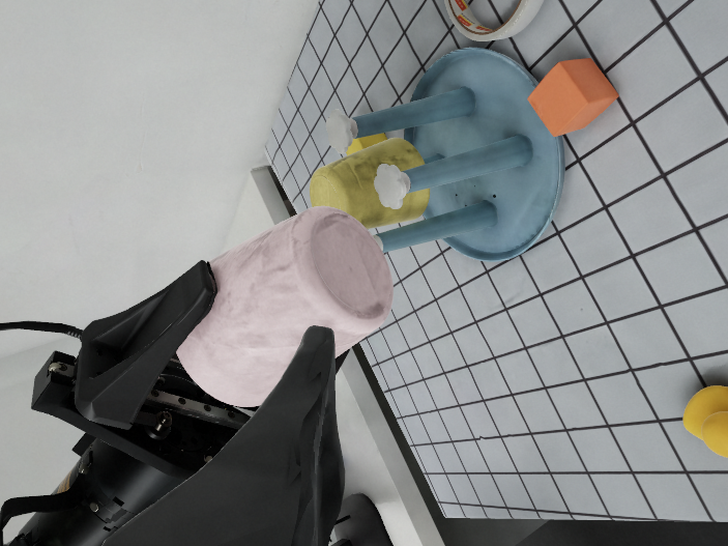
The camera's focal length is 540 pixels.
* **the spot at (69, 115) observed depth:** 594 mm
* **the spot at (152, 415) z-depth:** 250 mm
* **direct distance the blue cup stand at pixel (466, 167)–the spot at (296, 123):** 404 mm
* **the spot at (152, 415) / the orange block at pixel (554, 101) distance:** 311 mm
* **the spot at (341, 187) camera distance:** 428 mm
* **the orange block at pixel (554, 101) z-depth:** 366 mm
